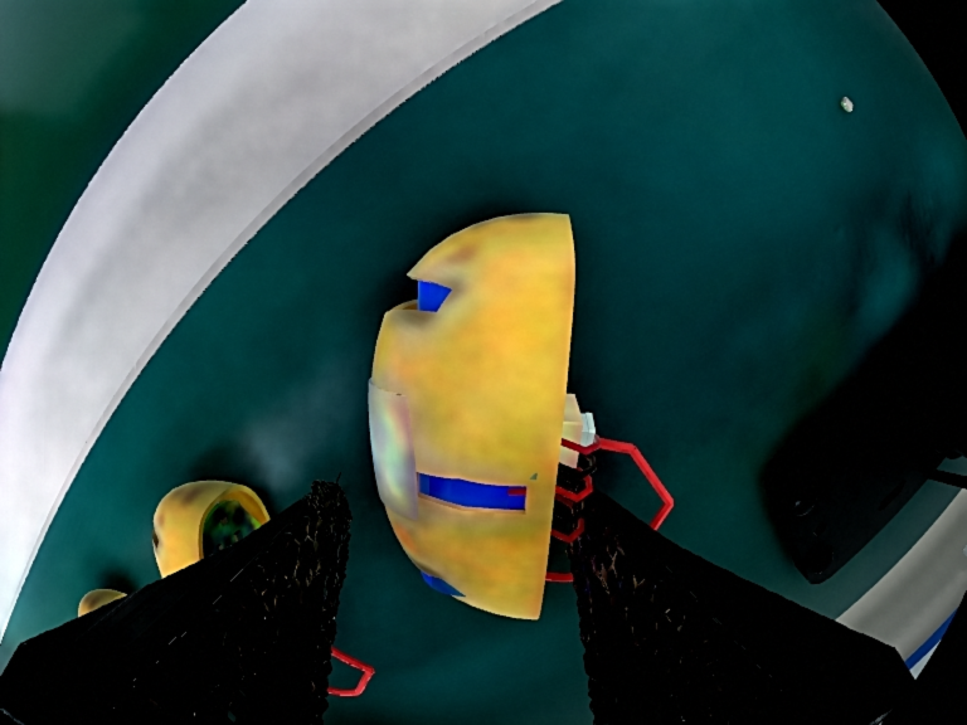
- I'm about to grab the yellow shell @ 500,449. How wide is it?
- 40 mm
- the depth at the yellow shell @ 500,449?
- 74 mm
